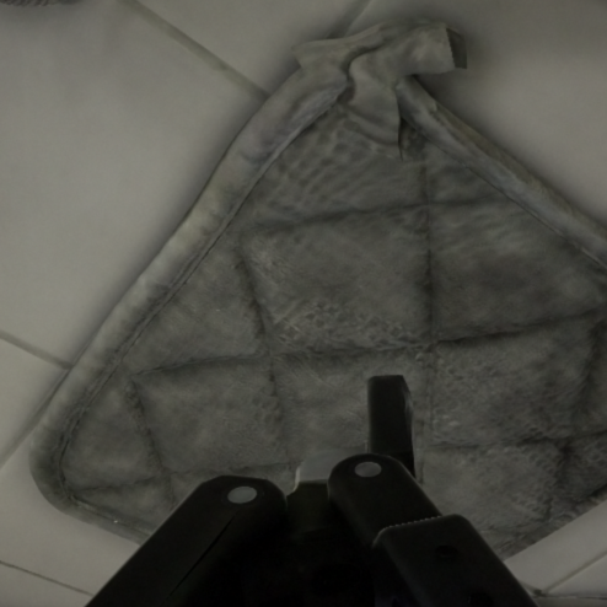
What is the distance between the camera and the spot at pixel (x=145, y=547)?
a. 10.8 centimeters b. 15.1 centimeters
a
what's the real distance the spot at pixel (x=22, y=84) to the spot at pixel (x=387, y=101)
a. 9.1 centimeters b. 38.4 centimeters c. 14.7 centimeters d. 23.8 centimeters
a
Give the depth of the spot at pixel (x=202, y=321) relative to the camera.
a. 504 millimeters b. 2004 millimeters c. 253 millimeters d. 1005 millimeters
c
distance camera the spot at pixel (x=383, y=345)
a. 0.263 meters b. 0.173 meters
a
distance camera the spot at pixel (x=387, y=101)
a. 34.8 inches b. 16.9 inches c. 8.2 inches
c
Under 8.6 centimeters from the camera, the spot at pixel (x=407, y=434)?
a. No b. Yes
a
